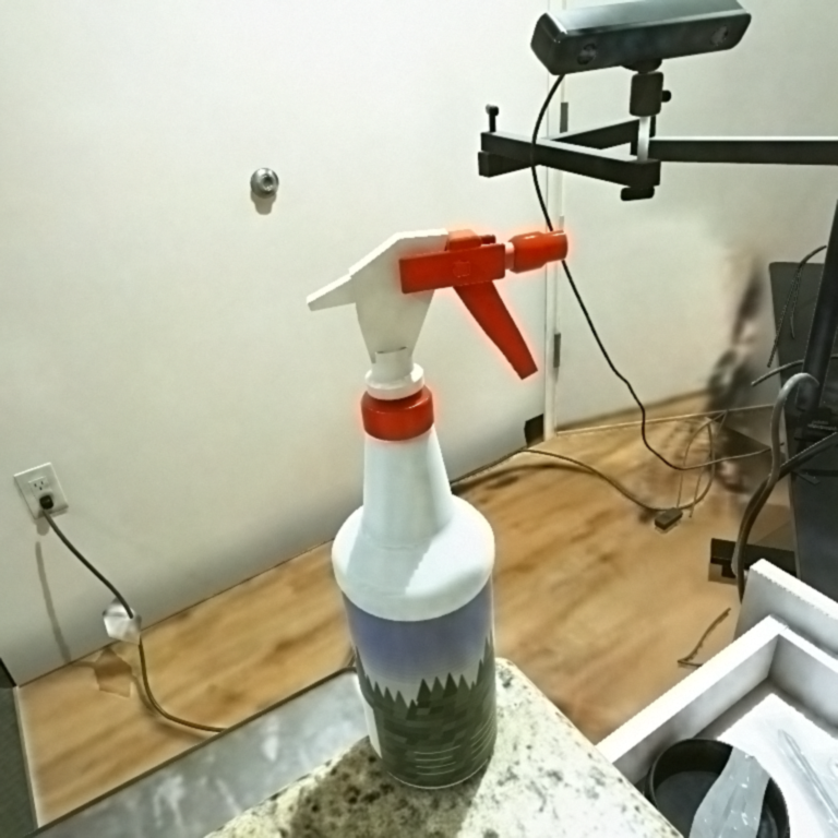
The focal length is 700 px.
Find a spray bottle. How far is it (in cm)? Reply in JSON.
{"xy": [399, 588], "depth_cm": 32.7}
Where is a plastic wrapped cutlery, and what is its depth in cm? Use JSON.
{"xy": [729, 800], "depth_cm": 47.7}
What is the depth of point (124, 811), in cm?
62.6
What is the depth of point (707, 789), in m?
0.52
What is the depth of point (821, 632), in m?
0.56
